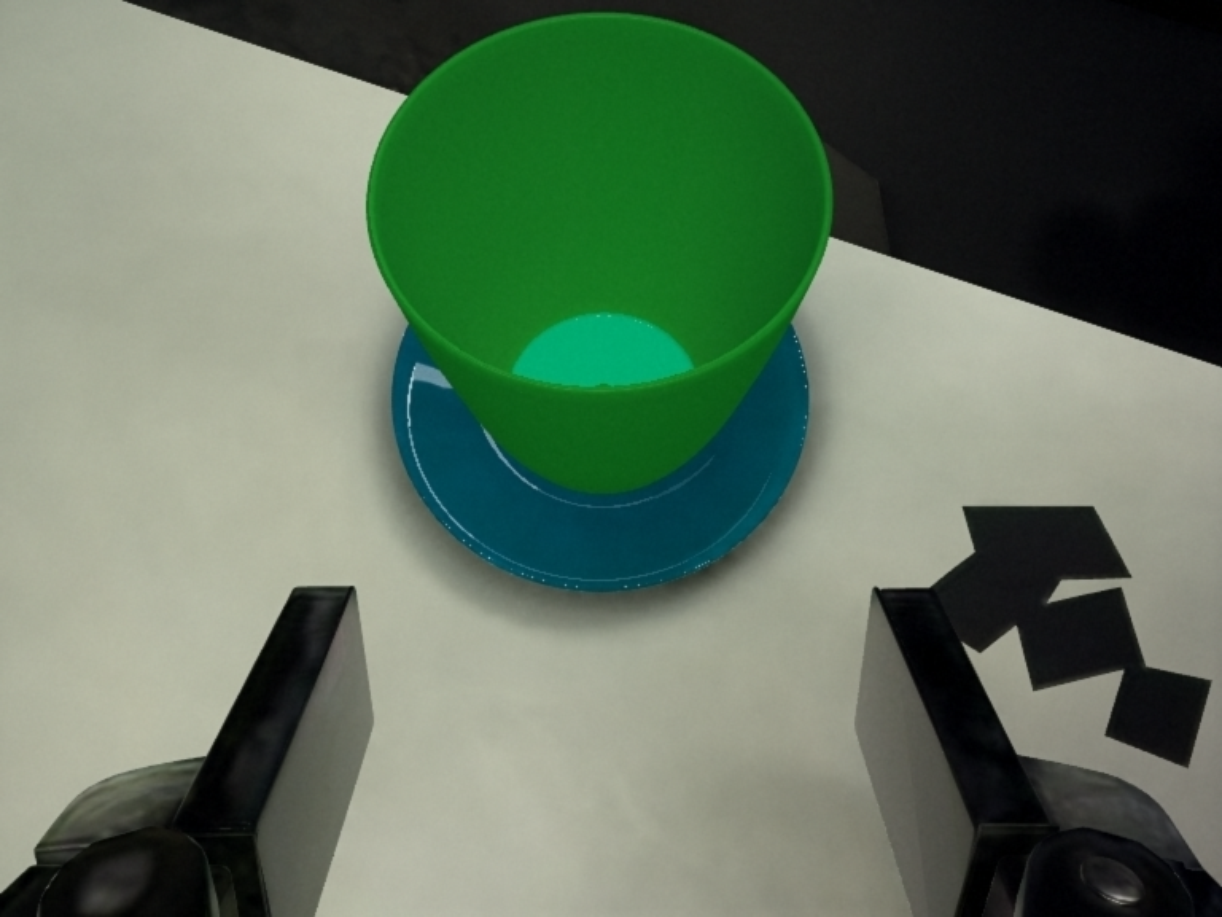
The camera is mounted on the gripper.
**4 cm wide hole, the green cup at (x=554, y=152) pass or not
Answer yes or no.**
No

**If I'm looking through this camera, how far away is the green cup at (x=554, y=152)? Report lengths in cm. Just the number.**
20.9

